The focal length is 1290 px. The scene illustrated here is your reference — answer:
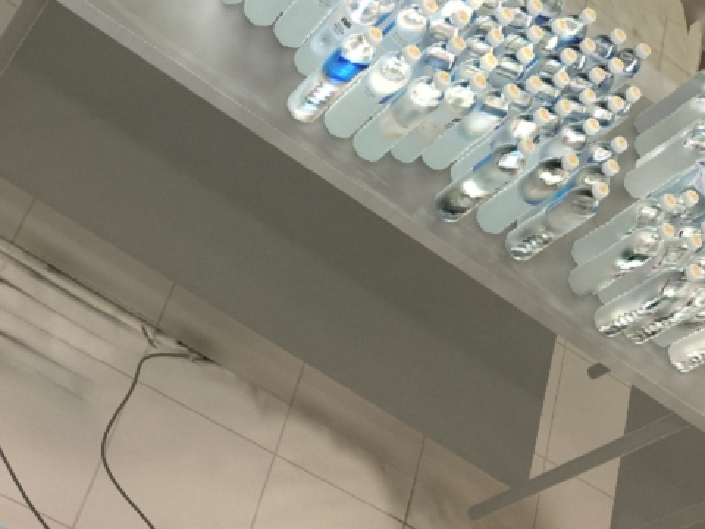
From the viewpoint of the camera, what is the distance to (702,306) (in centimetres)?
235.5

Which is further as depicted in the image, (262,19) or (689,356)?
(689,356)

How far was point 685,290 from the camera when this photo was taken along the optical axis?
2310 millimetres

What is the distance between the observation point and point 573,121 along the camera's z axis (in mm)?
2367

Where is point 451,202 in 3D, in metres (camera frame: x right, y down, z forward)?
(0.179, -0.112, 2.312)

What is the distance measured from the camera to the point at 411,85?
2170 mm

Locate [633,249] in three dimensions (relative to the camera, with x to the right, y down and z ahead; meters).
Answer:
(0.512, -0.028, 2.330)

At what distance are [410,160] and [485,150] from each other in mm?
138

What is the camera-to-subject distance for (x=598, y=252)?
2455 mm

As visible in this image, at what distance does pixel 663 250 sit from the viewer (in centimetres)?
235.8

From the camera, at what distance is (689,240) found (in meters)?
2.33

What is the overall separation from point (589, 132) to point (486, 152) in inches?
7.41

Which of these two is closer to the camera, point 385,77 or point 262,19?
point 385,77

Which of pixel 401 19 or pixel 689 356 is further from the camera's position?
pixel 689 356

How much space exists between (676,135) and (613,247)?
400 mm

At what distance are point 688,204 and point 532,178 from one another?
0.33 metres

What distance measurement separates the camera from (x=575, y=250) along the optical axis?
2.50 meters
